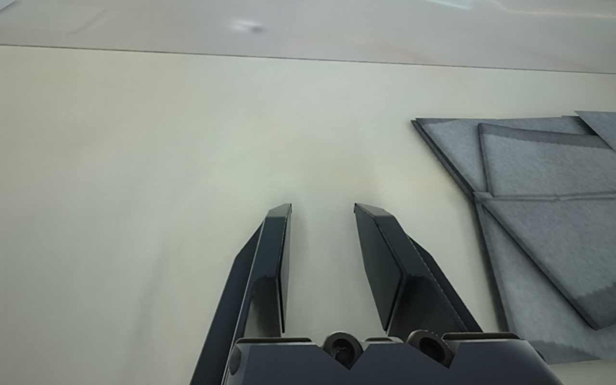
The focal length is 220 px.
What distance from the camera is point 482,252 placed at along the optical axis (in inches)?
5.13

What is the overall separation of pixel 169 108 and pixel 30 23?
0.214m

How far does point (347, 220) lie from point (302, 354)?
11.6 cm

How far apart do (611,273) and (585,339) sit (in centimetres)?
4.2

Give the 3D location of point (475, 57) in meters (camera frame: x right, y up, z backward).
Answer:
(0.195, 0.158, -0.255)

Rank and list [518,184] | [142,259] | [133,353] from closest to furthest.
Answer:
[133,353]
[142,259]
[518,184]

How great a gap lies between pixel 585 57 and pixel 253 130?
1.380ft

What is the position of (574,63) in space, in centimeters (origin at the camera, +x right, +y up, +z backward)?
(32.0, 15.5, -26.3)

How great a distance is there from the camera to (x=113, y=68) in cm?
20.0

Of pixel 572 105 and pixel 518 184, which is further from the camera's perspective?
pixel 572 105

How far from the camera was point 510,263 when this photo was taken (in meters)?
0.118

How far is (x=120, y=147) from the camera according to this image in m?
0.154

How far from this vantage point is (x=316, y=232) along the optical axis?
5.13 inches

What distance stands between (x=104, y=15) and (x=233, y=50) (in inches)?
6.38

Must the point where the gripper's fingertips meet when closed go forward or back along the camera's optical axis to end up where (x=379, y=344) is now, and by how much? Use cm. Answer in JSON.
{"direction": "back", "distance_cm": 8.1}

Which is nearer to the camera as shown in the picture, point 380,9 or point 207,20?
point 207,20

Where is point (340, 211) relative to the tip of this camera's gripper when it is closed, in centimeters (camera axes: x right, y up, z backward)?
(1.1, -0.9, -3.4)

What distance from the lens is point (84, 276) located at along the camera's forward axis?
0.110 metres

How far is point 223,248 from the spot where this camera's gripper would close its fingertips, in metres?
0.065

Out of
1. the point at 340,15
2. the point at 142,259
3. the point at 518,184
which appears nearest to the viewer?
the point at 142,259

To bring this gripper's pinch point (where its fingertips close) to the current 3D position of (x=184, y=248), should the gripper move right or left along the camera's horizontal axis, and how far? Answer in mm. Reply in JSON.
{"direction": "left", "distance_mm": 77}

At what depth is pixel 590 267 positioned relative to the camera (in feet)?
0.380

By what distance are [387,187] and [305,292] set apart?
0.087 m

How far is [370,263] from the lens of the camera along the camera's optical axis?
80 mm

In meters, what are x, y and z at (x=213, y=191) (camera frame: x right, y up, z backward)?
(-0.061, 0.001, -0.140)

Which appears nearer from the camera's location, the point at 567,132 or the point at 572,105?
the point at 567,132

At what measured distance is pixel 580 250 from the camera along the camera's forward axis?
120mm
